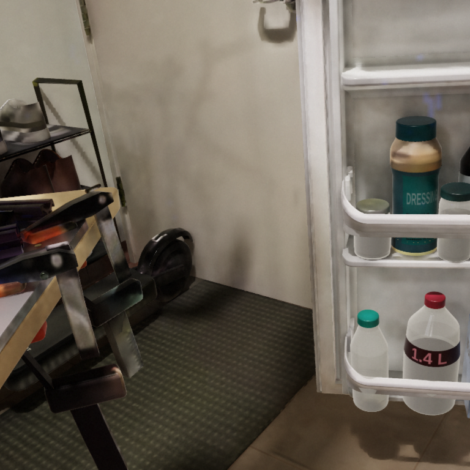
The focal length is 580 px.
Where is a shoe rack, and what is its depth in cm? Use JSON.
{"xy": [55, 134], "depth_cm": 171.2}
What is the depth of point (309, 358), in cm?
161.7
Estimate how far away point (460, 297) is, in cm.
117.2
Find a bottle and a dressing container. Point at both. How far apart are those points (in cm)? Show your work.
Bottle: pixel (363, 343), depth ≈ 110.0 cm
Dressing container: pixel (411, 184), depth ≈ 100.0 cm
Difference across the image ≈ 30.2 cm
Depth difference = 110.0 - 100.0 = 10.0 cm
Distance = sqrt(difference across the image^2 + depth difference^2) = sqrt(30.2^2 + 10.0^2) = 31.8 cm
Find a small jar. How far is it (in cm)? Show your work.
Pixel: (377, 250)
Edge pixels: (354, 247), (390, 249)
Apparent size = sqrt((390 - 354)^2 + (249 - 247)^2) = 36 px
Physical size ≈ 6.5 cm
Distance = focal length * physical size / apparent size = 580 * 6.5 / 36 = 104.7 cm
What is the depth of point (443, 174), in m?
1.072
